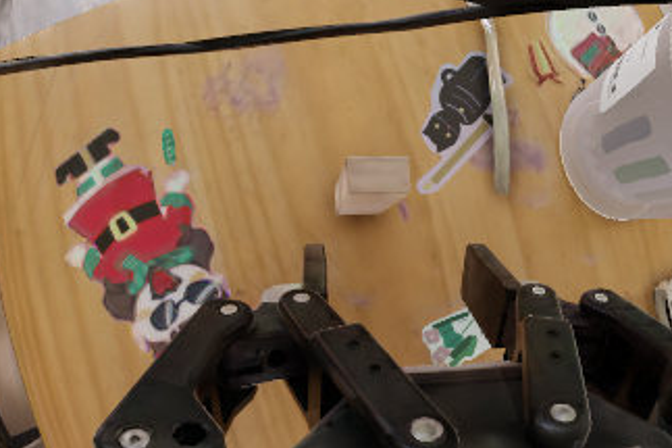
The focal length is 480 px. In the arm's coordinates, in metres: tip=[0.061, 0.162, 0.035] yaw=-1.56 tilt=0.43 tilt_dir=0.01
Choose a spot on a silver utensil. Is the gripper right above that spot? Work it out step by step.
Silver utensil: at (498, 105)
Where the gripper would land: (364, 265)
Gap right in the picture ~ 0.079 m
Gap up in the picture ~ 0.089 m
Picture right, in the arm's axes = (cos(yaw), sin(yaw)) = (cos(-1.56), sin(-1.56)) = (0.011, -1.000)
Picture up, in the arm's axes = (-sin(yaw), cos(yaw)) = (1.000, 0.011)
Move = gap right * picture right + gap up * picture up = 0.079 * (0.011, -1.000) + 0.089 * (1.000, 0.011) = (0.090, -0.078) m
Goal = tip + move = (0.061, 0.162) + (0.090, -0.078) = (0.151, 0.084) m
Distance to move = sqrt(0.090**2 + (-0.078)**2) = 0.119 m
Lined up (within 0.02 m)? 0.119 >= 0.02, so no
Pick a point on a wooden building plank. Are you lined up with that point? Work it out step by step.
Wooden building plank: at (358, 173)
Where the gripper would land: (364, 265)
Gap right in the picture ~ -0.012 m
Gap up in the picture ~ 0.035 m
Picture right, in the arm's axes = (cos(yaw), sin(yaw)) = (cos(-1.56), sin(-1.56)) = (0.011, -1.000)
Picture up, in the arm's axes = (-sin(yaw), cos(yaw)) = (1.000, 0.011)
Move = gap right * picture right + gap up * picture up = -0.012 * (0.011, -1.000) + 0.035 * (1.000, 0.011) = (0.035, 0.012) m
Goal = tip + move = (0.061, 0.162) + (0.035, 0.012) = (0.096, 0.174) m
Distance to move = sqrt(0.035**2 + 0.012**2) = 0.037 m
Lined up (within 0.02 m)? 0.037 >= 0.02, so no
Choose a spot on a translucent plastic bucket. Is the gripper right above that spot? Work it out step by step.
Translucent plastic bucket: at (645, 140)
Where the gripper would land: (364, 265)
Gap right in the picture ~ 0.117 m
Gap up in the picture ~ 0.050 m
Picture right, in the arm's axes = (cos(yaw), sin(yaw)) = (cos(-1.56), sin(-1.56)) = (0.011, -1.000)
Picture up, in the arm's axes = (-sin(yaw), cos(yaw)) = (1.000, 0.011)
Move = gap right * picture right + gap up * picture up = 0.117 * (0.011, -1.000) + 0.050 * (1.000, 0.011) = (0.051, -0.116) m
Goal = tip + move = (0.061, 0.162) + (0.051, -0.116) = (0.112, 0.046) m
Distance to move = sqrt(0.051**2 + (-0.116)**2) = 0.127 m
Lined up (within 0.02 m)? 0.127 >= 0.02, so no
